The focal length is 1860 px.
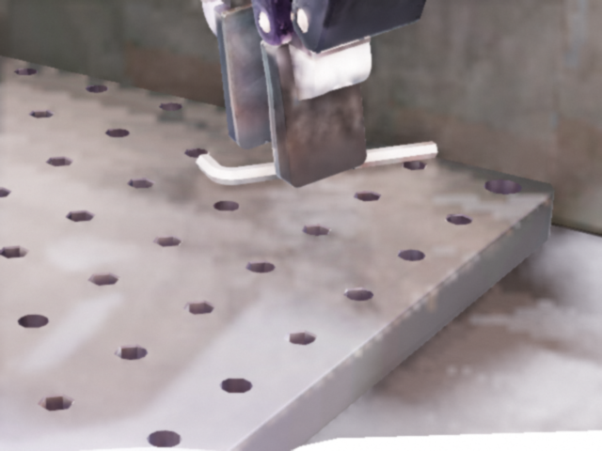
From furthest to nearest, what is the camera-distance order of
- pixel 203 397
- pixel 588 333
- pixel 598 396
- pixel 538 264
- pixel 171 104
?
pixel 171 104, pixel 538 264, pixel 588 333, pixel 598 396, pixel 203 397

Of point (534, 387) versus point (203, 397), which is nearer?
point (203, 397)

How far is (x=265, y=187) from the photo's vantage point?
1.529ft

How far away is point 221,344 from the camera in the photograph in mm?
387

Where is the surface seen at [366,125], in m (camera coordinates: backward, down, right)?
(-0.497, -0.027, 0.017)

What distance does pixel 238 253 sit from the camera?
16.89 inches

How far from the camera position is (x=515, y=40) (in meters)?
0.466

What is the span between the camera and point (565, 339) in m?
0.422

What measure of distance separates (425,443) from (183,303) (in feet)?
0.643

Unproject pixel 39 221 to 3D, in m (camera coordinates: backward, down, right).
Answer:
(-0.442, -0.001, -0.062)

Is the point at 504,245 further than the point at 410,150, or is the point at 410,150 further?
the point at 410,150

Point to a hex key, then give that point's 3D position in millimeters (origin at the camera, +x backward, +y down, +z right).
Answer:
[254, 176], at (-465, -12, -12)

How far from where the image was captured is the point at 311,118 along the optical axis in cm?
44.0

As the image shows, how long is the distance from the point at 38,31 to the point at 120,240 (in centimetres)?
13.0

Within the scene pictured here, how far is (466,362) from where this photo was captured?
0.410m

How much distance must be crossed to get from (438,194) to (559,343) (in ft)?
0.203

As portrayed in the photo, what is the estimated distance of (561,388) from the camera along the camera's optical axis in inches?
15.76

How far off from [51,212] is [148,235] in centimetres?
2.7
